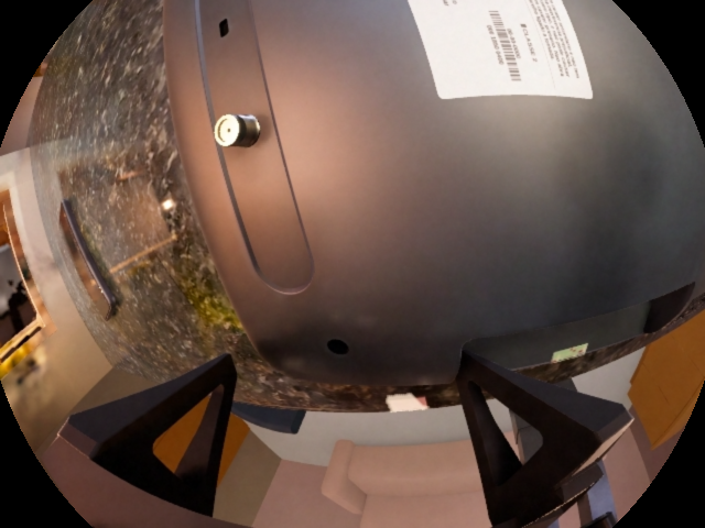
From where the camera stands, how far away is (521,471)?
48 millimetres

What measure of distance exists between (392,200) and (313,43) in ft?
0.16

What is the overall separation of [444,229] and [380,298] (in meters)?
0.03

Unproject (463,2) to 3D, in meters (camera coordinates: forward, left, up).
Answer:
(0.035, -0.028, 0.065)

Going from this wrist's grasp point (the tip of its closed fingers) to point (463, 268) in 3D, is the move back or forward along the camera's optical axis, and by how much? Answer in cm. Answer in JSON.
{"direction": "back", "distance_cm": 3.7}

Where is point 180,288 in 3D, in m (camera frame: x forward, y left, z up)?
(0.168, 0.135, -0.019)

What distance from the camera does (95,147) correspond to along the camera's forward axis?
134 millimetres

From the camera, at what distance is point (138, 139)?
0.12 metres

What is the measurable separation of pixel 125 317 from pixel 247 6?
0.34 m

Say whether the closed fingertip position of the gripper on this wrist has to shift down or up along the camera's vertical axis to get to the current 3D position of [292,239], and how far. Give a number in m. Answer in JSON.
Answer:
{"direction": "up", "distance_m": 0.053}

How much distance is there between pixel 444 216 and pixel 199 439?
11.7 centimetres

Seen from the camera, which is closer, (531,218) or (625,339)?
(531,218)

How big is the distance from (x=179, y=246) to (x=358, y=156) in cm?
15.3

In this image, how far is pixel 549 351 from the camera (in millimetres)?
105

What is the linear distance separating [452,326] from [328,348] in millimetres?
46

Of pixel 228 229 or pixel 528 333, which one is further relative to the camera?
pixel 528 333

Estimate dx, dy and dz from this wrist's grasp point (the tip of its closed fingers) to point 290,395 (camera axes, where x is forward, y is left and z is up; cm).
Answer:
(8.7, 4.9, -6.5)

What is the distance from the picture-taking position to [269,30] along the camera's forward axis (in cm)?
4.9

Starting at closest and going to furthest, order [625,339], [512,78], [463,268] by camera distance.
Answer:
[512,78]
[463,268]
[625,339]

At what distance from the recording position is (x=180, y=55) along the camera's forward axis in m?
0.06

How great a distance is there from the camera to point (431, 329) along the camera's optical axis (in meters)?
0.08

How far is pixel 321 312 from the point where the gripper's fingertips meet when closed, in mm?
34

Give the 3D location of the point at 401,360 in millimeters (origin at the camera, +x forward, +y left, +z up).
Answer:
(87, -18, -35)

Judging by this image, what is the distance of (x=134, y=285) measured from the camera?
0.19m

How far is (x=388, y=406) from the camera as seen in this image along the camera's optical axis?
17.0cm

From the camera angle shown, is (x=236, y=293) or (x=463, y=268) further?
(x=236, y=293)

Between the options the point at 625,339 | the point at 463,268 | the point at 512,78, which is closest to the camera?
the point at 512,78
